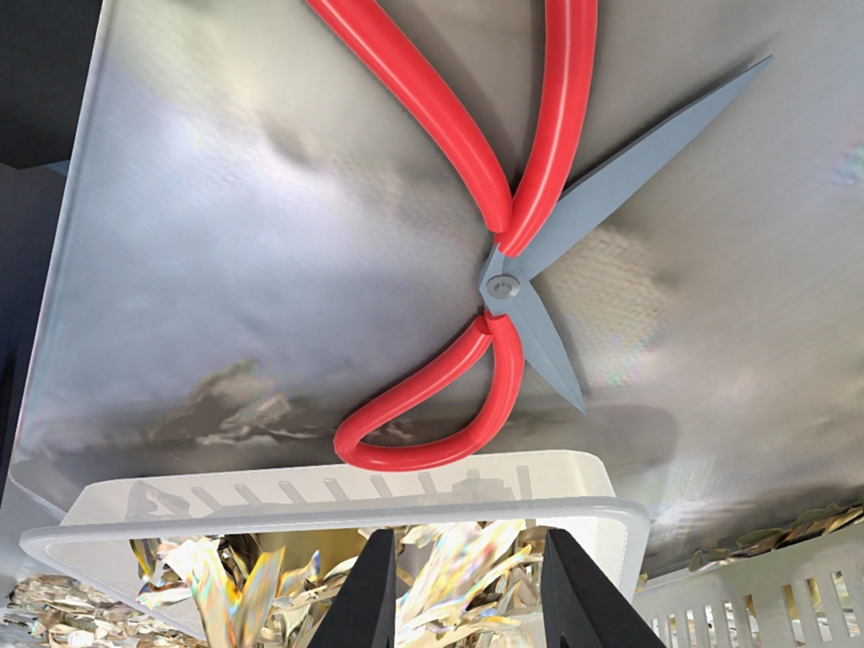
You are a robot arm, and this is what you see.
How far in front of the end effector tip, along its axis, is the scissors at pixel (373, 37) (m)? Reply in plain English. For the fingertips to be even with the scissors at pixel (373, 37), the arm must advance 0.049 metres.
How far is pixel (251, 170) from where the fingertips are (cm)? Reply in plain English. Measured at the fingertips, my distance to pixel (251, 170) is 9.8 centimetres.
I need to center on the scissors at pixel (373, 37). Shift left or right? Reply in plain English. In the photo, the scissors at pixel (373, 37) is found to the left of the gripper.
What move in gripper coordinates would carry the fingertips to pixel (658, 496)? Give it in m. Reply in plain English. In the end effector's own frame, reaching pixel (658, 496) takes a move of 0.097 metres to the right, 0.117 metres down and 0.135 metres forward.
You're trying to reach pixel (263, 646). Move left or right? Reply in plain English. Pixel (263, 646) lies to the gripper's left.
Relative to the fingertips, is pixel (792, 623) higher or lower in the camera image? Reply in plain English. Pixel (792, 623) is lower in the camera image.
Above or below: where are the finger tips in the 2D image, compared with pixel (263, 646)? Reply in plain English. In the 2D image, the finger tips are above pixel (263, 646).
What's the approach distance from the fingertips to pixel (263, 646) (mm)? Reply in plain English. The gripper's remaining advance to be level with pixel (263, 646) is 108 millimetres.
